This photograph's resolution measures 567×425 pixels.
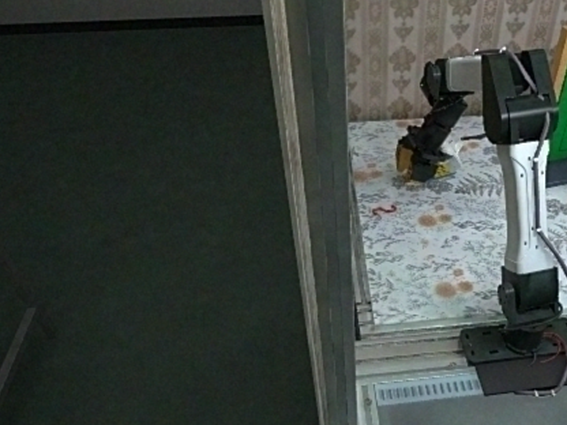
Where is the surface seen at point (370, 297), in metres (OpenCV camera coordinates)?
(0.174, 0.167, 0.980)

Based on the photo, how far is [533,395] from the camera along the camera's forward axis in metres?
0.76

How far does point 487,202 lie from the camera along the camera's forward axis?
1138 millimetres

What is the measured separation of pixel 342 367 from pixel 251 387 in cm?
133.5

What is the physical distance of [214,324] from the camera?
1974 mm

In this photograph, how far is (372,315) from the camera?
3.106ft

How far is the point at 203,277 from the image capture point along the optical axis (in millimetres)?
2175

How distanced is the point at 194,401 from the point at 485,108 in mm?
1366

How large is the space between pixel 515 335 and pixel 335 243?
551 mm

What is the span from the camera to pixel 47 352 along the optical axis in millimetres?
1978

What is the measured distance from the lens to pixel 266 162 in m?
2.76

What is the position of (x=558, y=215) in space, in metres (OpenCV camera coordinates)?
(0.607, 0.011, 1.076)

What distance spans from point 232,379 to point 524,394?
3.902 ft

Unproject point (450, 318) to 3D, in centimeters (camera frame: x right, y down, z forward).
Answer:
(30.7, 19.4, 90.1)

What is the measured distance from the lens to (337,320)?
44.7 centimetres

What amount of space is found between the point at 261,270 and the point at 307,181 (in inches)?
72.45

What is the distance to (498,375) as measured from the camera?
789mm

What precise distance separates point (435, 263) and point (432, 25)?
63.7 cm
